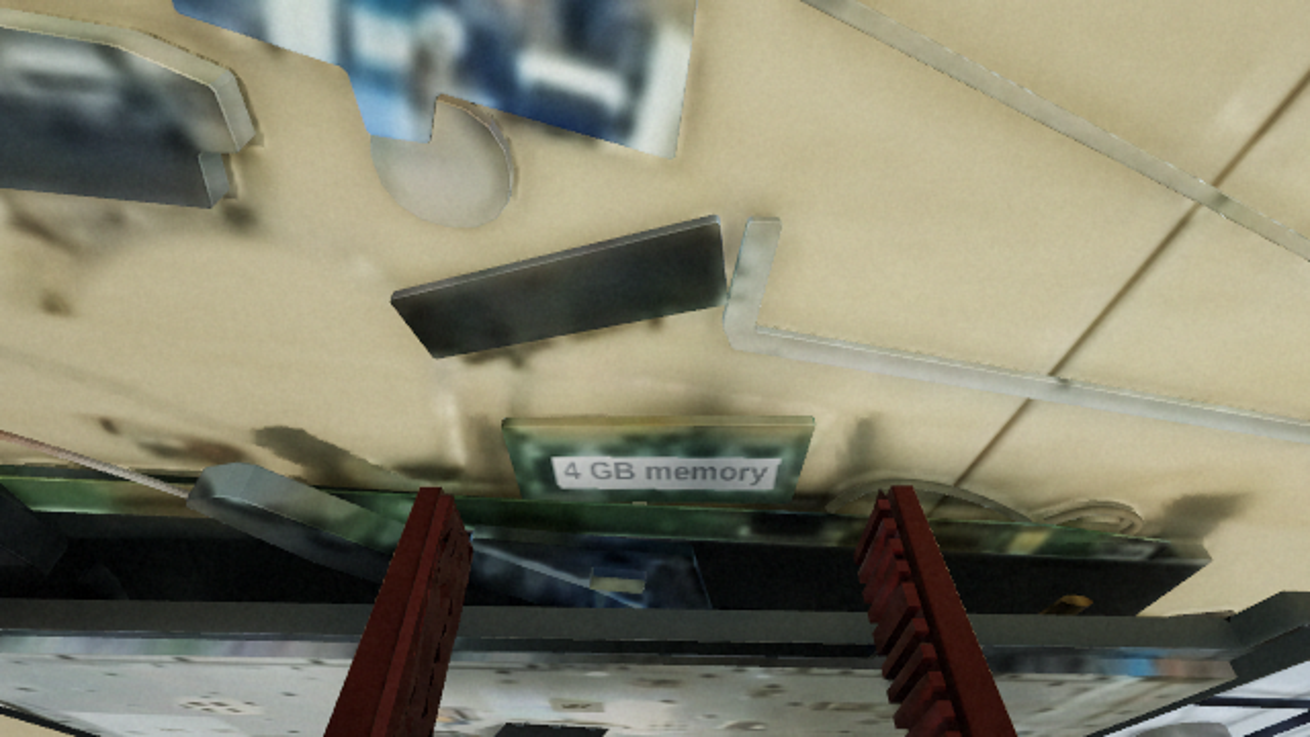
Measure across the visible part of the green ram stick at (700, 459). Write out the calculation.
True size ≈ 6.7 cm
Opposite edges: (510, 459), (804, 459)
Apparent size = 804 − 510 = 294 px
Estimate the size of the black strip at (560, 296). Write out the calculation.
True size ≈ 5.9 cm
Opposite edges: (413, 331), (724, 258)
Apparent size = √((724 − 413)² + (331 − 258)²) = 319 px
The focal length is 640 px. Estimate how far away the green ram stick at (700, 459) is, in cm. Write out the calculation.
Distance from the camera = focal length × true size / apparent size = 640 × 6.7 / 294 = 14.6 cm
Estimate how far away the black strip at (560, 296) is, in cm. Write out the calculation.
Distance from the camera = focal length × true size / apparent size = 640 × 5.9 / 319 = 11.8 cm
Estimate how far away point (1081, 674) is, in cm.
16.0
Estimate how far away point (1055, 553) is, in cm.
17.1
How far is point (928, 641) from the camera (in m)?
0.098
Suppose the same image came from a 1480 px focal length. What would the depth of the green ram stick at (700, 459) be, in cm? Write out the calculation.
Distance from the camera = focal length × true size / apparent size = 1480 × 6.7 / 294 = 33.7 cm
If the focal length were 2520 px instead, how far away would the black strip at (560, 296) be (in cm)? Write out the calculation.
Distance from the camera = focal length × true size / apparent size = 2520 × 5.9 / 319 = 46.6 cm
